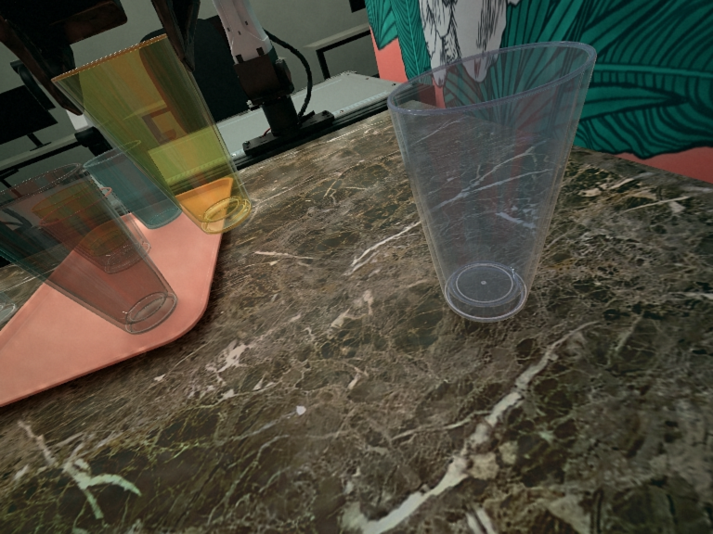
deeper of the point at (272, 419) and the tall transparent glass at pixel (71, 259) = The tall transparent glass at pixel (71, 259).
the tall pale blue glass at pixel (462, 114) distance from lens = 0.11m.
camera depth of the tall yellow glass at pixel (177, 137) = 0.22m.
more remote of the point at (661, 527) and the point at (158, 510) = The point at (158, 510).
